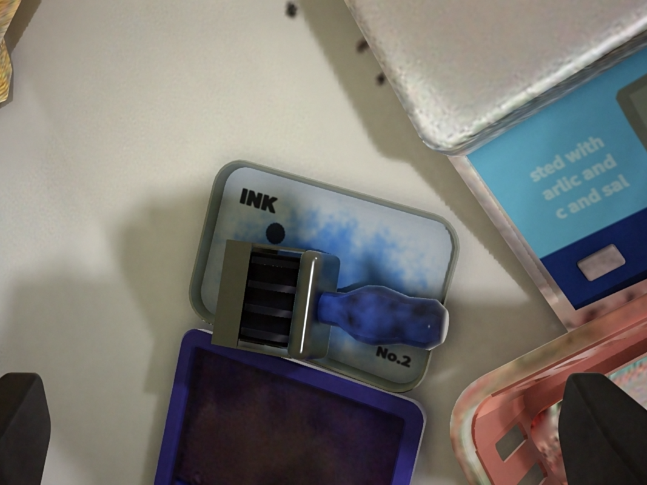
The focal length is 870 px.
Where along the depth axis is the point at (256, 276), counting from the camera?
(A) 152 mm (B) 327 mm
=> (B)
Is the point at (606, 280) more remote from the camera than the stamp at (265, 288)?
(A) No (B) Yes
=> (A)
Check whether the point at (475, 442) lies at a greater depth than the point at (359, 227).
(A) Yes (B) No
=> (B)
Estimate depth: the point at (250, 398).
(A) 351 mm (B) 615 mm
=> (A)
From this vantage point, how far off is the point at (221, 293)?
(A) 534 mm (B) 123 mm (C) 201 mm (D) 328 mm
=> (D)
